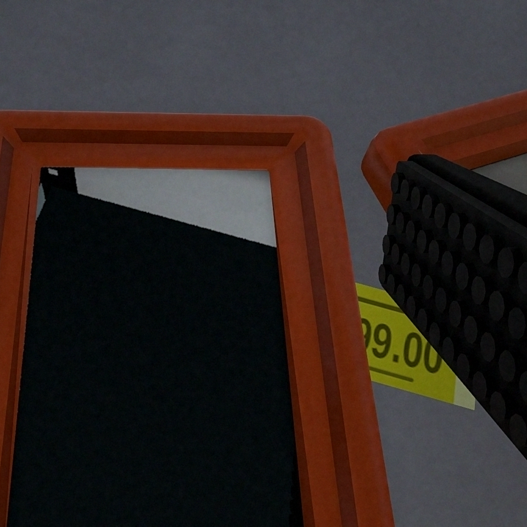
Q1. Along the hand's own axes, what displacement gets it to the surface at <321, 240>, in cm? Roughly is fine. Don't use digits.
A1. Three centimetres to the right, one centimetre down, one centimetre forward.

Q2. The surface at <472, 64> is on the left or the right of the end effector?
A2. Right.

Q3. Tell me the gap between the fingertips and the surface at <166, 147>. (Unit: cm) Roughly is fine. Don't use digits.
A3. Three centimetres.

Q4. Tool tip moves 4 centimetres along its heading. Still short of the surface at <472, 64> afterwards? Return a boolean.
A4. True

